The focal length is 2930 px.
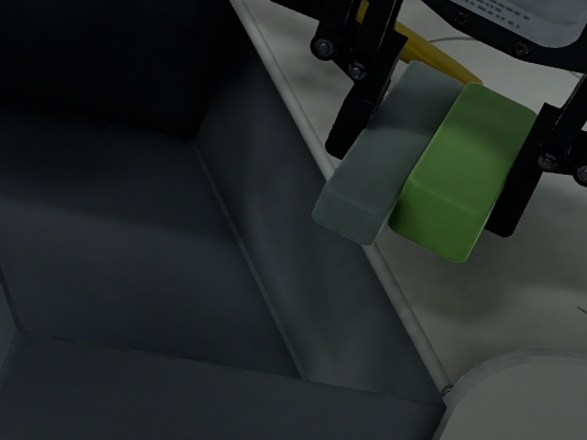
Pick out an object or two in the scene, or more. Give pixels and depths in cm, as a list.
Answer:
- green block (423, 152): 74.5 cm

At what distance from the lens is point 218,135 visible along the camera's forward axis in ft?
3.006

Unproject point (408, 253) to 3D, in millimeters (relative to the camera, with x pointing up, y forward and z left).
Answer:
(-9, 772, -30)

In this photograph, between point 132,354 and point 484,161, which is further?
point 484,161

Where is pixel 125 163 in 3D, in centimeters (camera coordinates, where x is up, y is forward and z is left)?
(1.7, 90.3, 5.2)

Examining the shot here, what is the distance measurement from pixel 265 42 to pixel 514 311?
0.473 ft

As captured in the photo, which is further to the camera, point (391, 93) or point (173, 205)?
point (173, 205)

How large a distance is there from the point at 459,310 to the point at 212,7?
19.2 cm

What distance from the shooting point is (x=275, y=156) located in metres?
0.876

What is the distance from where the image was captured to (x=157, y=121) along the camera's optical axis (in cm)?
92.5

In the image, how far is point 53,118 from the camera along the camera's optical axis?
910 mm

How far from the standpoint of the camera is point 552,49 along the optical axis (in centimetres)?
72.1

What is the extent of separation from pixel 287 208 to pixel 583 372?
16.2 cm

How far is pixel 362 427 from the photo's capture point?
2.355 ft

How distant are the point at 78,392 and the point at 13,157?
0.661 ft

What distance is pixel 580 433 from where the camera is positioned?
733 millimetres

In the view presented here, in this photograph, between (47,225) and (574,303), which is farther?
(47,225)

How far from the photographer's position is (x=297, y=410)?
709 millimetres
